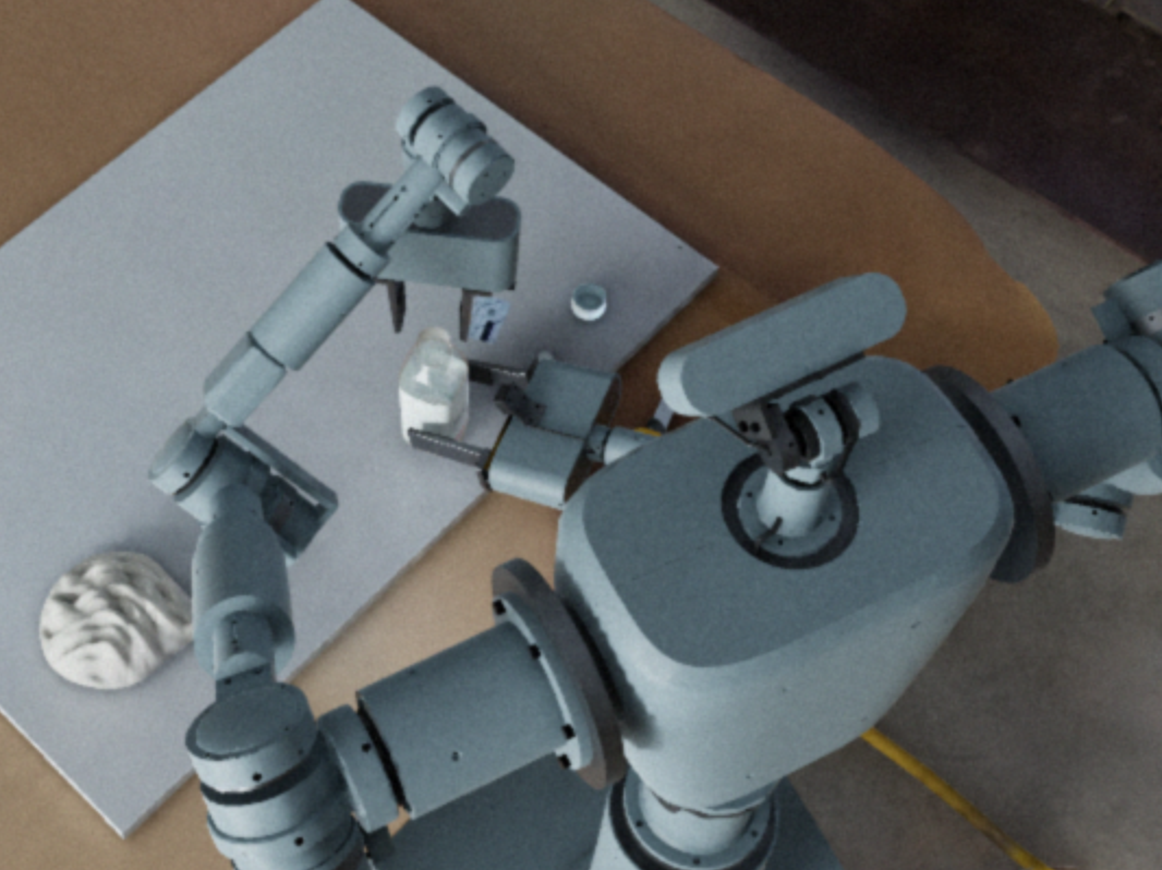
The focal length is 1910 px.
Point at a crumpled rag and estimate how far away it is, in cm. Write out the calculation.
Pixel: (140, 613)
Endpoints: (53, 667), (168, 575)
Size in pixels = sqrt((168 - 53)**2 + (667 - 575)**2) = 147 px
Physical size ~ 14.6 cm
Distance = focal length * physical size / size in pixels = 1910 * 14.6 / 147 = 189.7 cm
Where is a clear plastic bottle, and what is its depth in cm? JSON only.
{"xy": [432, 358], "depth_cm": 191.0}
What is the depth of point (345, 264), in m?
1.550
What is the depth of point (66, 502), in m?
2.030
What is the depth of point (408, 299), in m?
2.158
